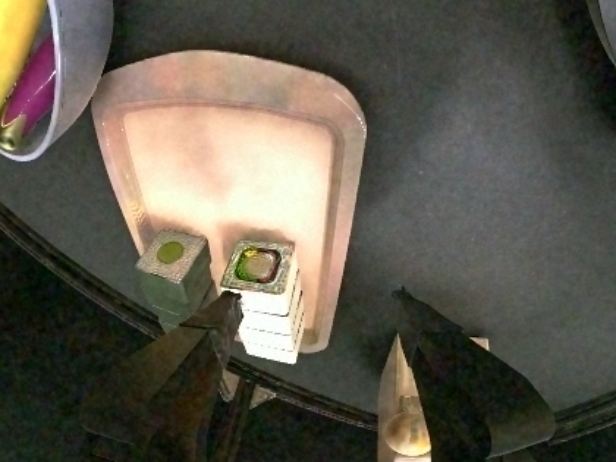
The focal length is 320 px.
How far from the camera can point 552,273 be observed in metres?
0.162

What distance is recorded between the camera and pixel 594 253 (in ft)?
0.470

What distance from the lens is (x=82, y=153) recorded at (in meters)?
0.179

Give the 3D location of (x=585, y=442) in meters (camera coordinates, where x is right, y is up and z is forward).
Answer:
(0.525, -0.403, 0.355)

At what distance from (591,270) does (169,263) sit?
0.886ft

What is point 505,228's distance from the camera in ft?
0.494

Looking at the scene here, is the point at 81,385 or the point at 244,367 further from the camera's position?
the point at 244,367

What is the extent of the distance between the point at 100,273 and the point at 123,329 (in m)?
0.069

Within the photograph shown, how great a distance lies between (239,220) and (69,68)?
0.123 meters

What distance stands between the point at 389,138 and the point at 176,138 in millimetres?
106

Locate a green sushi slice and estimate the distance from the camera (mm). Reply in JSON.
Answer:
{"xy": [188, 307], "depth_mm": 194}

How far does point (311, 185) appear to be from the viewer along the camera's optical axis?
15.8 cm

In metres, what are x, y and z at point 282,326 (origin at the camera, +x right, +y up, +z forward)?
(-0.015, -0.056, 0.183)

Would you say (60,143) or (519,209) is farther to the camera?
(60,143)

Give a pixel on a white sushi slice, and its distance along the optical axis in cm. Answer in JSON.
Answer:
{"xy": [273, 321], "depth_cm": 18.2}

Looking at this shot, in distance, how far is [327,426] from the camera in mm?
372

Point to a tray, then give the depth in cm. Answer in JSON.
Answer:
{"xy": [255, 143], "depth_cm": 14.8}

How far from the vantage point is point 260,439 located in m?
0.315

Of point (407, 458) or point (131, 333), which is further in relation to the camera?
point (131, 333)

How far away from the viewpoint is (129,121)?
15.2cm

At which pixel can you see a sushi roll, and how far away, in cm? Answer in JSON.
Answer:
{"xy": [163, 272], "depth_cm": 17.7}
